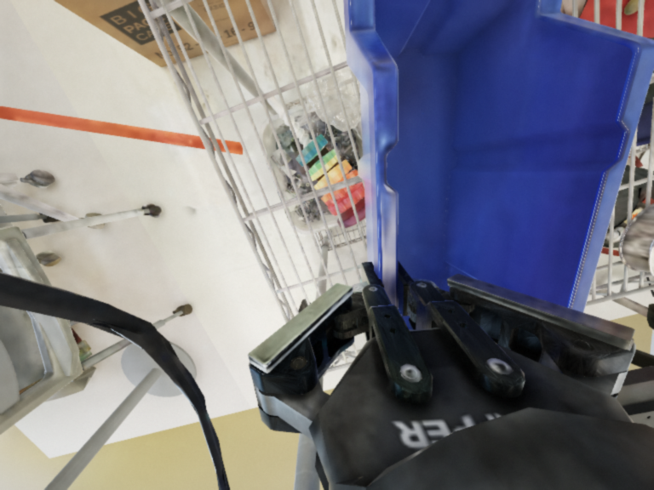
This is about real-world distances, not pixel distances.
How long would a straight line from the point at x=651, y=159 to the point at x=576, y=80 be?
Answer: Approx. 26.3 cm.
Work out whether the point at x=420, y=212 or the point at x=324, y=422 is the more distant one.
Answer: The point at x=420, y=212.
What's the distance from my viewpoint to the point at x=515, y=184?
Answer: Approx. 17.9 cm.
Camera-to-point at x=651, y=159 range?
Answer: Approx. 26.6 cm.
